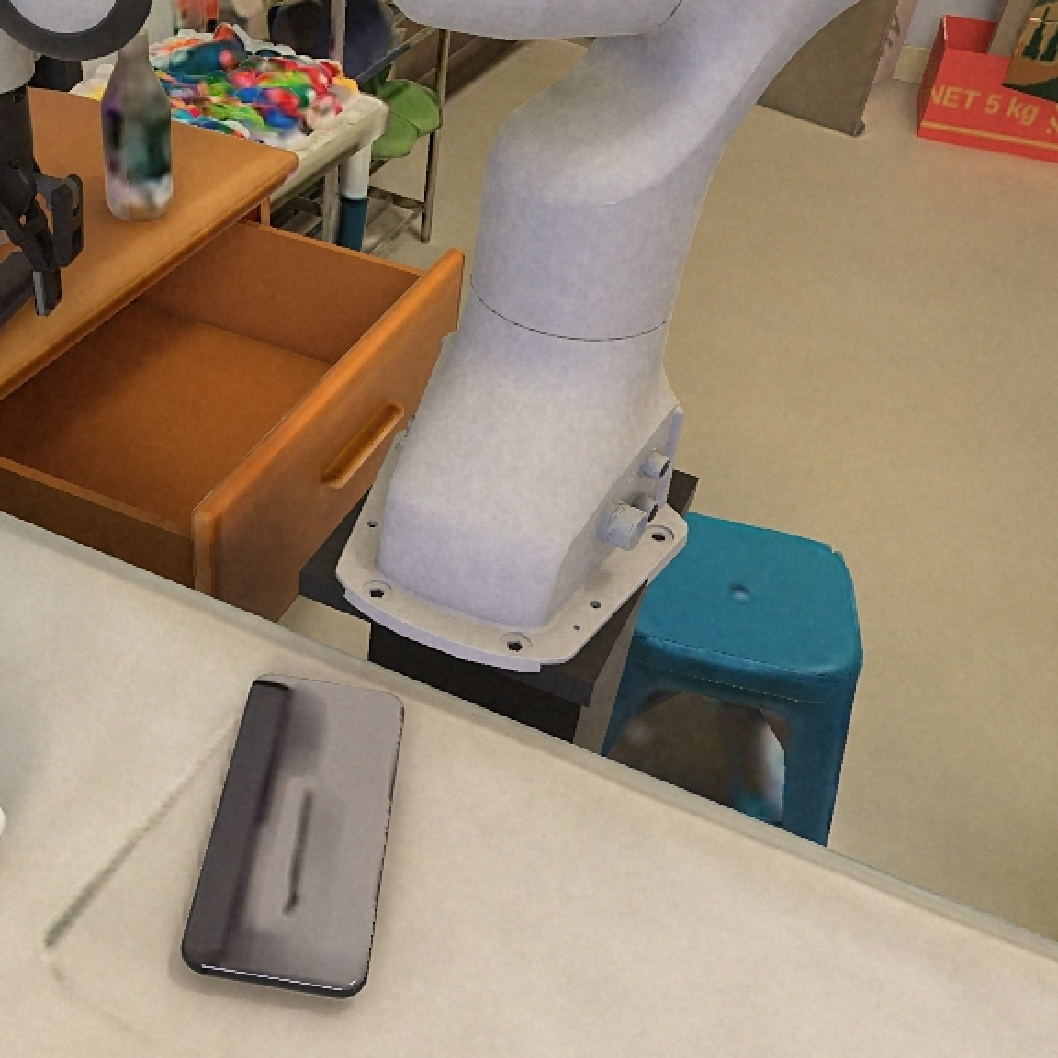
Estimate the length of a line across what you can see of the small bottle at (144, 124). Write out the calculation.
True span: about 5.6 cm
Opposite edges: (101, 127), (170, 123)
Span in the image = sqrt((170 - 101)^2 + (127 - 123)^2) = 69 px
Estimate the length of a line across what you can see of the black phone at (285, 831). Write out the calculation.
True span: about 7.7 cm
Opposite edges: (214, 819), (385, 850)
Span in the image = sqrt((385 - 214)^2 + (850 - 819)^2) = 174 px
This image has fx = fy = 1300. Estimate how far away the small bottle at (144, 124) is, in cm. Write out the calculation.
Depth = focal length * true span / span in the image = 1300 * 5.6 / 69 = 105.5 cm
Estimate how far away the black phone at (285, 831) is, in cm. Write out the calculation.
Depth = focal length * true span / span in the image = 1300 * 7.7 / 174 = 57.5 cm
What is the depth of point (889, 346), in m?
1.985
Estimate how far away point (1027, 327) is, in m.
2.056
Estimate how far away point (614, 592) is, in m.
0.711
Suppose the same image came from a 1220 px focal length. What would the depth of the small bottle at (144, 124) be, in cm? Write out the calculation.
Depth = focal length * true span / span in the image = 1220 * 5.6 / 69 = 99.0 cm
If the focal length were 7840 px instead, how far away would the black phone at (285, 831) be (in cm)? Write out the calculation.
Depth = focal length * true span / span in the image = 7840 * 7.7 / 174 = 346.9 cm
